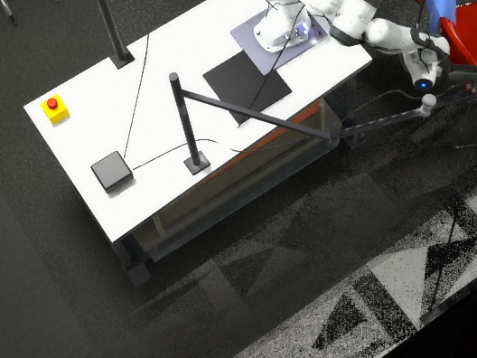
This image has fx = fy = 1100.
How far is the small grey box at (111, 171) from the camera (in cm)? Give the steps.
Real span: about 12.2 cm
Edges: (103, 158), (121, 186)
Span in the image = sqrt((121 - 103)^2 + (186 - 158)^2) = 33 px
Distance = focal length * real span / span in the image = 1100 * 12.2 / 33 = 406.7 cm
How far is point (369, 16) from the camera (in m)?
3.77
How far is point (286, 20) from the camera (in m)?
4.15
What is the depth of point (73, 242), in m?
4.76
